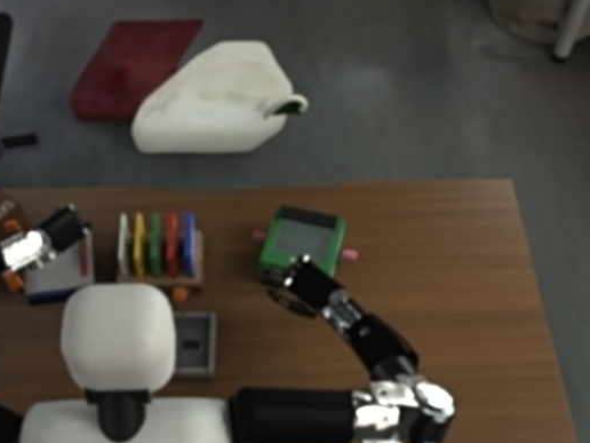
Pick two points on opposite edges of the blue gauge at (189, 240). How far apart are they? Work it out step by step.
True size ≈ 13.8 cm
Opposite edges: (189, 212), (189, 278)
Size in the image = 278 - 212 = 66 px
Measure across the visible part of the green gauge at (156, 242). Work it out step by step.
True size ≈ 13.8 cm
Opposite edges: (156, 213), (156, 279)
Size in the image = 279 - 213 = 66 px
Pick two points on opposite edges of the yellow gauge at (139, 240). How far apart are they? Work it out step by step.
True size ≈ 12.7 cm
Opposite edges: (138, 275), (141, 215)
Size in the image = sqrt((141 - 138)^2 + (275 - 215)^2) = 60 px
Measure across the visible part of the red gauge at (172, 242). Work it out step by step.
True size ≈ 13.8 cm
Opposite edges: (171, 279), (173, 212)
Size in the image = sqrt((173 - 171)^2 + (279 - 212)^2) = 67 px
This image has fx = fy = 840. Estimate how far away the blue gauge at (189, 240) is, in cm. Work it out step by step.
Depth = focal length * true size / size in the image = 840 * 13.8 / 66 = 175.6 cm
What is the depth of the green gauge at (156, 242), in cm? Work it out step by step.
Depth = focal length * true size / size in the image = 840 * 13.8 / 66 = 175.6 cm
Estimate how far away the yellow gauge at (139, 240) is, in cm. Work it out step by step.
Depth = focal length * true size / size in the image = 840 * 12.7 / 60 = 177.8 cm
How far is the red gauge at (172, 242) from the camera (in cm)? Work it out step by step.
Depth = focal length * true size / size in the image = 840 * 13.8 / 67 = 173.0 cm
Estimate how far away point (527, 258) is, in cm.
181.1
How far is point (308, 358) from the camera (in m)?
1.698
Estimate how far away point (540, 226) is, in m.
2.766
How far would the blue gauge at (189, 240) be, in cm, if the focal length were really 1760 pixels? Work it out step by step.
Depth = focal length * true size / size in the image = 1760 * 13.8 / 66 = 368.0 cm
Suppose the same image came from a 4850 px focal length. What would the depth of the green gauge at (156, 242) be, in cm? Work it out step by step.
Depth = focal length * true size / size in the image = 4850 * 13.8 / 66 = 1014.1 cm
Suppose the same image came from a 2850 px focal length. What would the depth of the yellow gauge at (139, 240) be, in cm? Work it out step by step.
Depth = focal length * true size / size in the image = 2850 * 12.7 / 60 = 603.2 cm
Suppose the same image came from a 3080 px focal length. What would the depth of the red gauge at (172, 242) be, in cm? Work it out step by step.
Depth = focal length * true size / size in the image = 3080 * 13.8 / 67 = 634.4 cm
